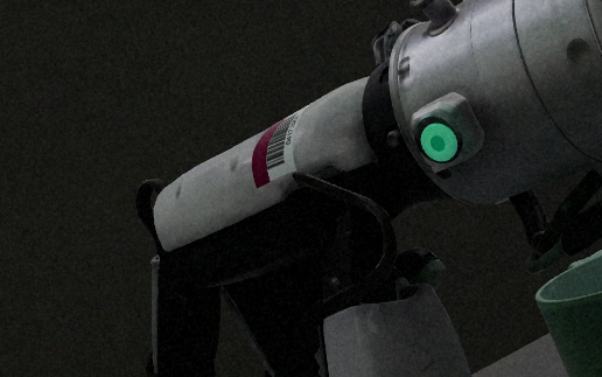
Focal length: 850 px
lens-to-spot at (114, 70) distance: 86.4 centimeters.
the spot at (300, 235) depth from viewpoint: 25.1 centimeters.
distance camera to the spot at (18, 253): 82.9 centimeters.
